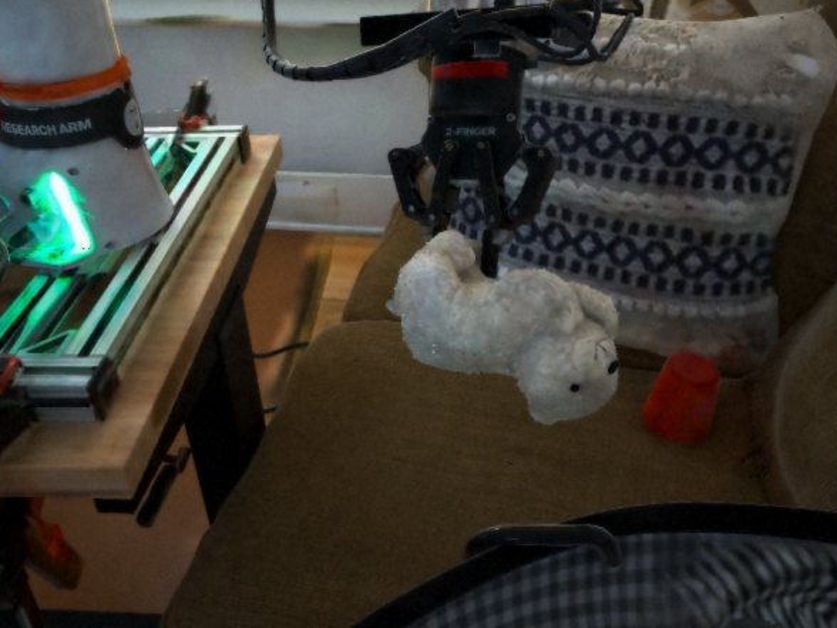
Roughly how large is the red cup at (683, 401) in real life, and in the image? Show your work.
Physical size ≈ 10.3 cm
Opposite edges: (667, 438), (704, 357)
Apparent size = sqrt((704 - 667)^2 + (438 - 357)^2) = 89 px
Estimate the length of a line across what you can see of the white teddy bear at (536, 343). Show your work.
Physical size ≈ 16.7 cm
Opposite edges: (395, 285), (617, 377)
Apparent size = sqrt((617 - 395)^2 + (377 - 285)^2) = 240 px
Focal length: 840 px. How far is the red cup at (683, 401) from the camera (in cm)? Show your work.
Distance = focal length * physical size / apparent size = 840 * 10.3 / 89 = 97.2 cm
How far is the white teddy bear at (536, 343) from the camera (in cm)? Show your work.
Distance = focal length * physical size / apparent size = 840 * 16.7 / 240 = 58.5 cm
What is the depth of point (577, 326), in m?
0.572
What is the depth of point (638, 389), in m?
1.046
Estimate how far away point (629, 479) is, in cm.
91.0
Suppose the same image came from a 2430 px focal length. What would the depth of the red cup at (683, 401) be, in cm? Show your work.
Distance = focal length * physical size / apparent size = 2430 * 10.3 / 89 = 281.2 cm
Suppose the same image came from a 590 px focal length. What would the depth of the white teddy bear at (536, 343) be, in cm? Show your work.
Distance = focal length * physical size / apparent size = 590 * 16.7 / 240 = 41.1 cm
